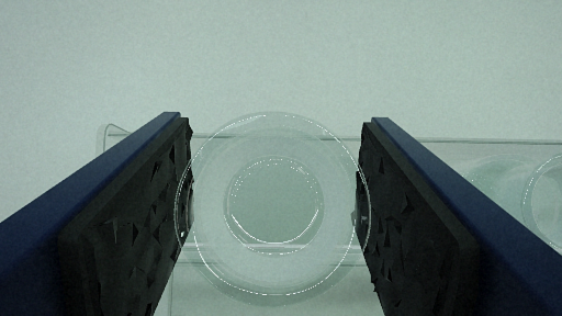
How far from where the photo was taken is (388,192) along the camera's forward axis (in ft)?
0.208

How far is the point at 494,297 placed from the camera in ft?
0.121

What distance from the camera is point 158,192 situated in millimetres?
65

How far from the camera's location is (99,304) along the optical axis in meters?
0.043

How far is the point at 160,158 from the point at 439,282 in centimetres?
4.5

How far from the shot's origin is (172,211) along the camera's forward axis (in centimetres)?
7.2

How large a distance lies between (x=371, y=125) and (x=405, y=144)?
0.051 feet

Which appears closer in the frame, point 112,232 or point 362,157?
point 112,232

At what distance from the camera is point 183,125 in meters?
0.082

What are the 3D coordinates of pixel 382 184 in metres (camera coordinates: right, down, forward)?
(0.017, 0.005, 0.068)

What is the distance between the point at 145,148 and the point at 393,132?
44mm

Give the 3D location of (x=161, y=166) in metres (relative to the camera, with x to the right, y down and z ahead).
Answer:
(-0.019, 0.001, 0.065)

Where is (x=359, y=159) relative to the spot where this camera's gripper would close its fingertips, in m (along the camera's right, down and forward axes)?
(0.018, -0.003, -0.005)

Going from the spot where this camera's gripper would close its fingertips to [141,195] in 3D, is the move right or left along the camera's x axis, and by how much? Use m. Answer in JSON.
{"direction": "left", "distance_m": 0.018}

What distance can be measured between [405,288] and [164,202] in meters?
0.041

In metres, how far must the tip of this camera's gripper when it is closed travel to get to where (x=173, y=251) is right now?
0.028

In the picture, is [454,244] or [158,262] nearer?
[454,244]

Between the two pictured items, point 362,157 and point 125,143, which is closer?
point 125,143

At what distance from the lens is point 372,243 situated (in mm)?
73

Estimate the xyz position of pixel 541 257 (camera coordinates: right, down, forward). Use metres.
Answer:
(0.024, 0.009, 0.036)

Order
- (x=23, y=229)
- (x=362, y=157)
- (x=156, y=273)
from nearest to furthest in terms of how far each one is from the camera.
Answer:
(x=23, y=229), (x=156, y=273), (x=362, y=157)

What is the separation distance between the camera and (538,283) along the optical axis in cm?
3.3

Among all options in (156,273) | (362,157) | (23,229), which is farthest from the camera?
(362,157)

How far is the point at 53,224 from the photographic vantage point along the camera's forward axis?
40 millimetres
